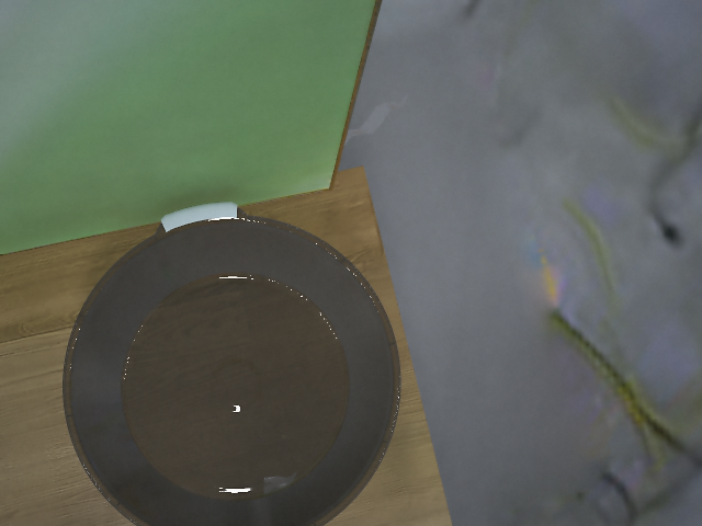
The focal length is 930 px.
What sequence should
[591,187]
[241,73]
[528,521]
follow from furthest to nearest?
[591,187] > [528,521] > [241,73]

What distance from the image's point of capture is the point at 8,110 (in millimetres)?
756

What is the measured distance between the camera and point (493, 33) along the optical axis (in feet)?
6.762

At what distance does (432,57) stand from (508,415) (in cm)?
78.4

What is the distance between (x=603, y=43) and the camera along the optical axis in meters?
2.082

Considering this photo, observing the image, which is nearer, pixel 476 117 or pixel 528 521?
pixel 528 521

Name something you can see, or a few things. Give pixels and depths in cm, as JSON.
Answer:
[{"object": "dark translucent basin", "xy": [208, 328], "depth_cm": 118.2}]

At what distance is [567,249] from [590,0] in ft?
1.875

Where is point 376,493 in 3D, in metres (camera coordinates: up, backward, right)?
(-0.290, -1.173, 0.032)

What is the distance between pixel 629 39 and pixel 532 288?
610mm

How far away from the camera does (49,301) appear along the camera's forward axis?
3.838 ft

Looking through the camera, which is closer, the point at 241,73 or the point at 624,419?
the point at 241,73

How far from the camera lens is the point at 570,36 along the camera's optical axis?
6.816 feet

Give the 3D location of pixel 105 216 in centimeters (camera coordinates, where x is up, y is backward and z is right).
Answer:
(5.6, -111.8, -29.6)

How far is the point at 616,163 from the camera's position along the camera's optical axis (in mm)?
2037

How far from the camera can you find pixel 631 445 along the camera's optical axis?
6.347 feet

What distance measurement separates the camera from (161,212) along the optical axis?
1.157 m

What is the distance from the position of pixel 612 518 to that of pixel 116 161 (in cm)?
138.1
